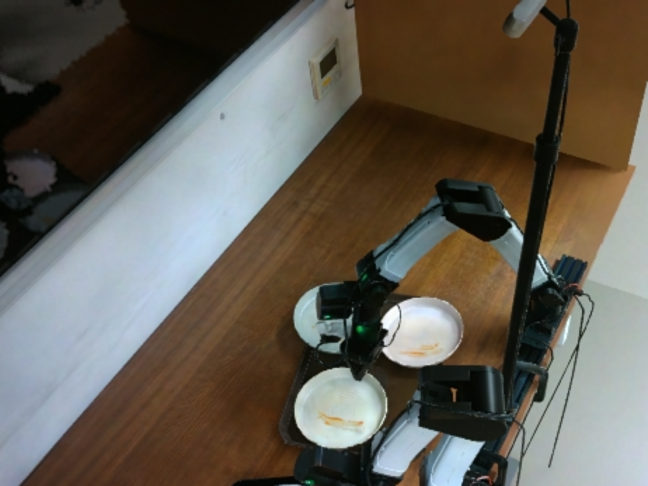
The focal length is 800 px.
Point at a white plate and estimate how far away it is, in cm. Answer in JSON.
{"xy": [347, 402], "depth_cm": 163.7}
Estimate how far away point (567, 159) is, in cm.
212.9
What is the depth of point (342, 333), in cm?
162.4
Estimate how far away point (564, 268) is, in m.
1.853
